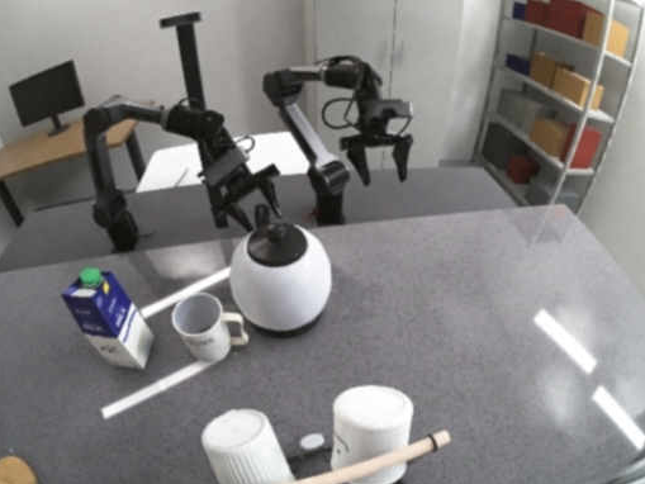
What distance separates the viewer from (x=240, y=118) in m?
2.275

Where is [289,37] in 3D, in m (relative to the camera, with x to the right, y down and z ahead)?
(-0.202, -1.382, 1.940)

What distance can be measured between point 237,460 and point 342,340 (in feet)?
1.035

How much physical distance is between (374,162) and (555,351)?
6.029ft

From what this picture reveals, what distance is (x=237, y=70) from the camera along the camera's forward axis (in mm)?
2029

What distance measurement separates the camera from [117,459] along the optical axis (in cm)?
36.4

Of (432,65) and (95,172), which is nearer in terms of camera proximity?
(95,172)

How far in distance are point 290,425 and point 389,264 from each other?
38.7cm

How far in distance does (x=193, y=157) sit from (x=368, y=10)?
1245mm

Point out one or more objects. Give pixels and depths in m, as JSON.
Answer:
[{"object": "kettle", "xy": [297, 304], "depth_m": 0.482}, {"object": "white cup", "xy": [207, 345], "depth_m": 0.468}, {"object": "black wire cup rack", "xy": [425, 446], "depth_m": 0.263}]

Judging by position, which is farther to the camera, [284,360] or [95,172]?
[95,172]

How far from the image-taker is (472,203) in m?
0.997

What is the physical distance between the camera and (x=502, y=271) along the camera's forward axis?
0.678 metres

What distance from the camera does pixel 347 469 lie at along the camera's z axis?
9.87 inches

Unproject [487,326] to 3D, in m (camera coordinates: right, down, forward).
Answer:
(0.319, 0.159, 0.572)

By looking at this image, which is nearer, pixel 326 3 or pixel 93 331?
pixel 93 331

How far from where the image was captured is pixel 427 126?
2.063 m

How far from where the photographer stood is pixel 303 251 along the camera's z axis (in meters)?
0.487
